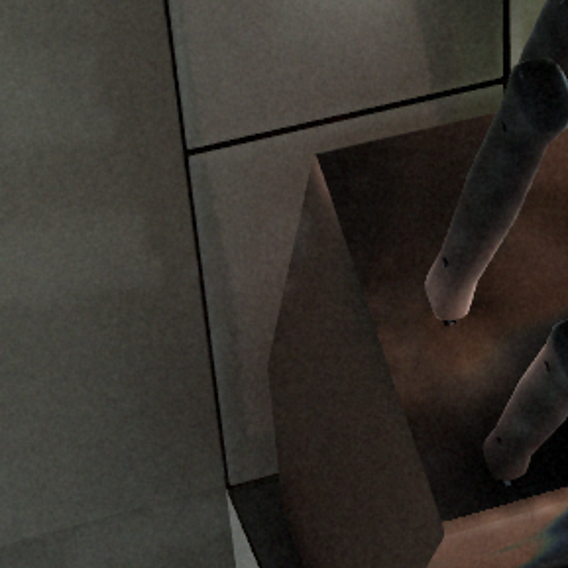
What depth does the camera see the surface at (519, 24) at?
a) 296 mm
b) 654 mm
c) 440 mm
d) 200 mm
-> b) 654 mm
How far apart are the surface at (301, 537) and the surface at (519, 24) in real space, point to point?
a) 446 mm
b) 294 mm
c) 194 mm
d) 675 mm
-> c) 194 mm
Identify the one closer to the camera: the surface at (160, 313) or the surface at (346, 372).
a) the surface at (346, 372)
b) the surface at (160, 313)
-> a) the surface at (346, 372)
